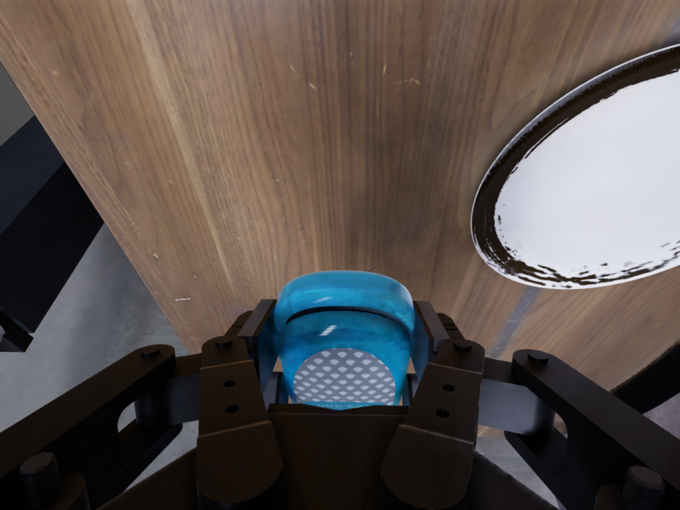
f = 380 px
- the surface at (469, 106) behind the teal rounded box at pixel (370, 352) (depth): 157 millimeters.
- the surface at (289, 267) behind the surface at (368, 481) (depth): 377 millimeters.
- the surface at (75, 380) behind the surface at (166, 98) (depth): 687 millimeters.
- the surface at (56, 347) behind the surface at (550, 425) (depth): 940 millimeters.
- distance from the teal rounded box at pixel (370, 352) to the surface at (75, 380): 1130 millimeters.
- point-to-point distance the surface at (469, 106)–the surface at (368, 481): 287 millimeters.
